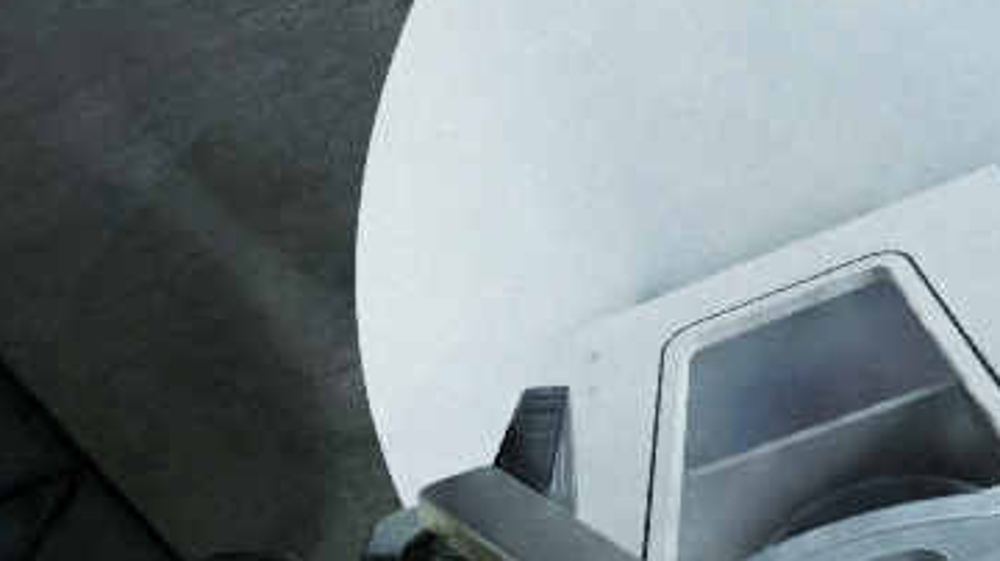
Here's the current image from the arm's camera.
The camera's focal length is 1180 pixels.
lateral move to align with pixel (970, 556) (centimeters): right: 8.1
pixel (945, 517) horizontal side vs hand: right
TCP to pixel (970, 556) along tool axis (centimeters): 19.5
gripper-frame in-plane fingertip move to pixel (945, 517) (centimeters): right: 6.9, down: 14.2
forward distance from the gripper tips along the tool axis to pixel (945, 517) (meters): 0.193
